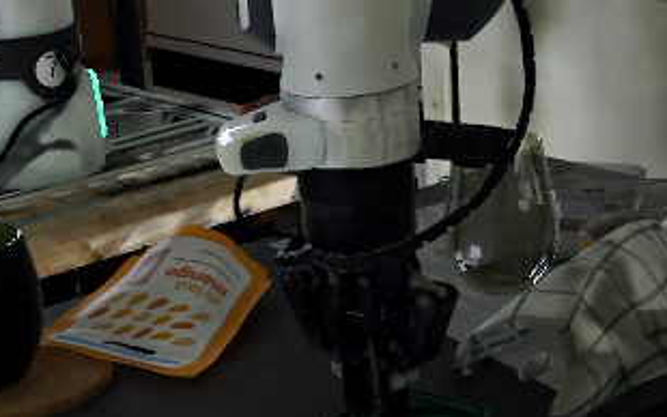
### 7.5 ft — is the white checked towel at (612, 293) closer than that to the camera? Return a boolean.
true

### Can you tell how far the orange snack pouch at (171, 308) is from the camera in feet?
The orange snack pouch at (171, 308) lies at roughly 5.2 ft from the camera.

### Please tell me the depth of point (18, 95) as seen from the camera. I need it in feet.
The camera is separated from point (18, 95) by 6.3 ft.

### Work out how far point (117, 377) is from the camera's viewpoint. I need it in feet.
The range from the camera to point (117, 377) is 5.0 ft.

### What is the depth separation between point (274, 136) and point (267, 282), the farther of the two in feet?
Point (267, 282) is farther from the camera than point (274, 136) by 1.1 ft.

### point (16, 243) further from lens than point (20, 52)
Return a boolean.
false

### I'd like the distance from the camera to point (362, 261). I need it in feet.
Measured from the camera, point (362, 261) is 4.2 ft away.

